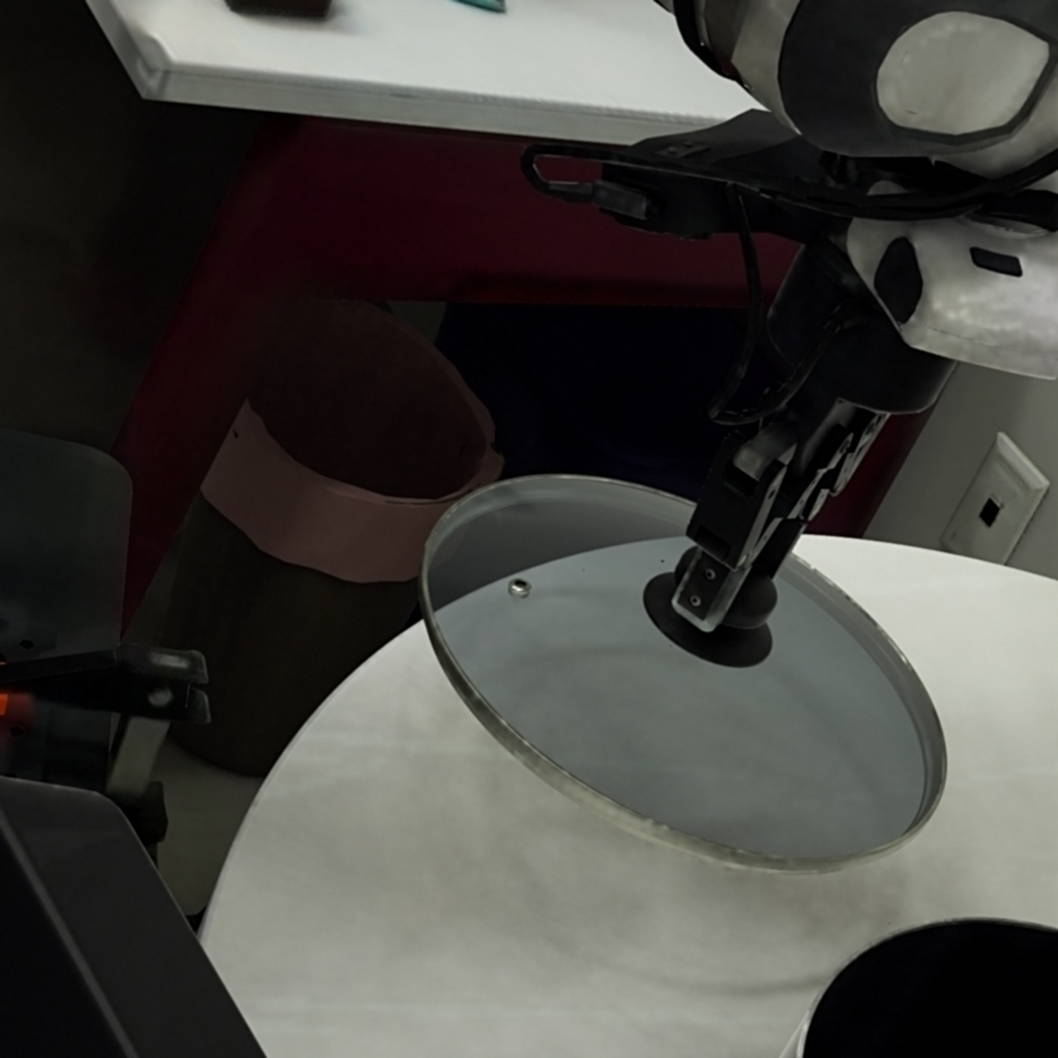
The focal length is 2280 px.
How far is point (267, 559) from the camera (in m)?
1.889
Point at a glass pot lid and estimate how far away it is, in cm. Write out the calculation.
Location: (696, 739)
Edge pixels: (424, 546), (936, 808)
Apparent size = sqrt((936 - 424)**2 + (808 - 546)**2) = 575 px
True size ~ 24.3 cm
Depth = focal length * true size / apparent size = 2280 * 24.3 / 575 = 96.4 cm
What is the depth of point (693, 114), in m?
1.641
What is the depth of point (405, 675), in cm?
102.0
